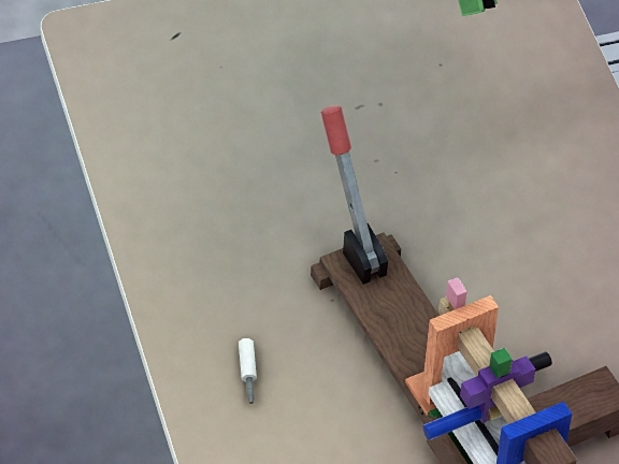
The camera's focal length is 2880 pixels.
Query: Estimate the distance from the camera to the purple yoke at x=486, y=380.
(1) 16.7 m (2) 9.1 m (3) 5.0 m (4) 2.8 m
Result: (4) 2.8 m
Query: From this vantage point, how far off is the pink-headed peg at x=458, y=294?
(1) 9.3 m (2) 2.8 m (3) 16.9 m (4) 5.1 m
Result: (2) 2.8 m
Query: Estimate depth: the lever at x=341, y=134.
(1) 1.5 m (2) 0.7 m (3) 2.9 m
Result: (3) 2.9 m
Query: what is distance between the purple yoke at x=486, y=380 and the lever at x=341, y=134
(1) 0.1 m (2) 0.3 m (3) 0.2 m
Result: (2) 0.3 m
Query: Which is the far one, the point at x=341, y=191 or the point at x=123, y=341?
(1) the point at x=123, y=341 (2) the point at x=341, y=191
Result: (1) the point at x=123, y=341
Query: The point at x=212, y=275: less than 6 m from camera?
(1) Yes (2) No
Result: (1) Yes
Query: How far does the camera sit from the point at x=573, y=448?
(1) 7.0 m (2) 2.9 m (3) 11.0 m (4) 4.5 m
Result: (2) 2.9 m
